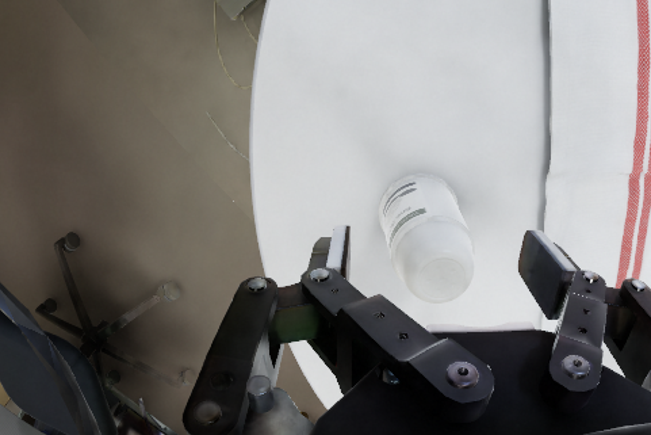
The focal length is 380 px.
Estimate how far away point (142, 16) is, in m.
0.787
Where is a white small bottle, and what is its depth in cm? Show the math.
Pixel: (427, 212)
Opposite edges: (388, 251), (466, 225)
Apparent size = √((466 - 388)² + (251 - 225)²) = 82 px
Actual size ≈ 3.7 cm
Depth = focal length · actual size / apparent size = 380 · 3.7 / 82 = 17.1 cm
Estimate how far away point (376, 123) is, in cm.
19.4
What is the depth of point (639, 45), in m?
0.160
